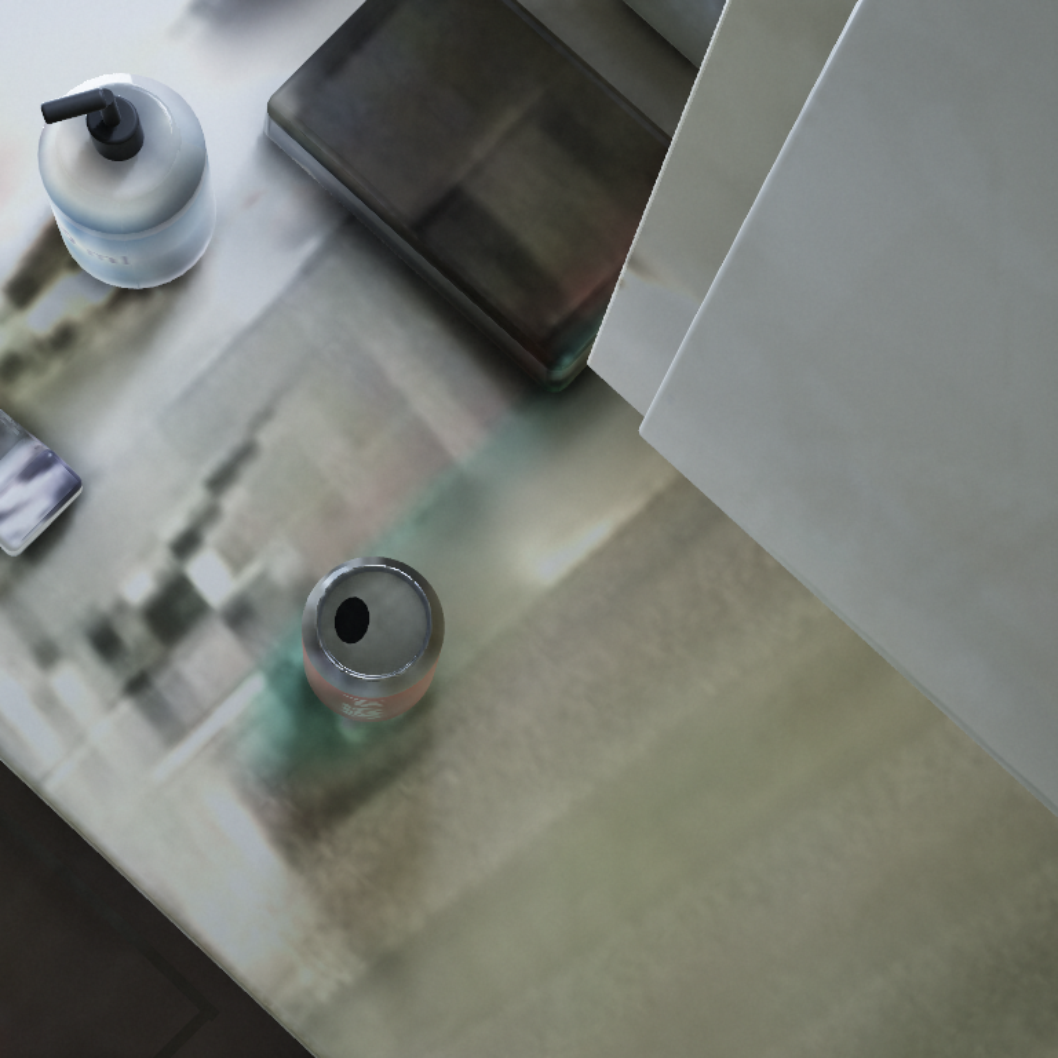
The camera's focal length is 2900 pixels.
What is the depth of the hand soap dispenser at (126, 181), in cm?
137.1
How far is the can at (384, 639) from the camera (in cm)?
133.7
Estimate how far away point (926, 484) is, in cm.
87.2
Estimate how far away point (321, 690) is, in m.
1.385
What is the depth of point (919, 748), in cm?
144.7
